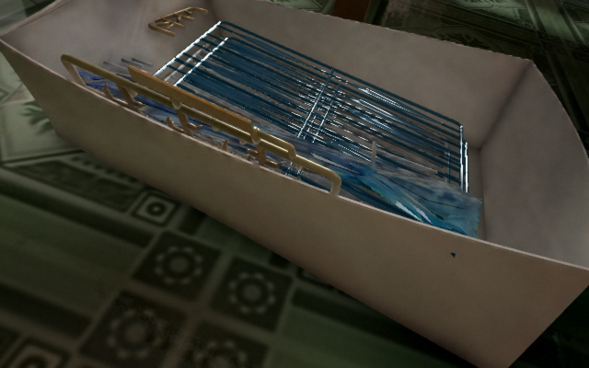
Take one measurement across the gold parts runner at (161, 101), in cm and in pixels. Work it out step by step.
Actual span ~ 14.3 cm
Endpoints: (61, 55), (341, 184)
Span in pixels = sqrt((341 - 61)**2 + (184 - 55)**2) = 308 px
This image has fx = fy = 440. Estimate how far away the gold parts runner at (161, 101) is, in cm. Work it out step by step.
Distance = focal length * actual span / span in pixels = 440 * 14.3 / 308 = 20.4 cm
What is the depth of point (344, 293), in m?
0.264
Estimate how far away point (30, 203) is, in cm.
26.5
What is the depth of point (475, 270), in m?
0.200
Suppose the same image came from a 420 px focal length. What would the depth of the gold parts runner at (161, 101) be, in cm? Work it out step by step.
Distance = focal length * actual span / span in pixels = 420 * 14.3 / 308 = 19.5 cm
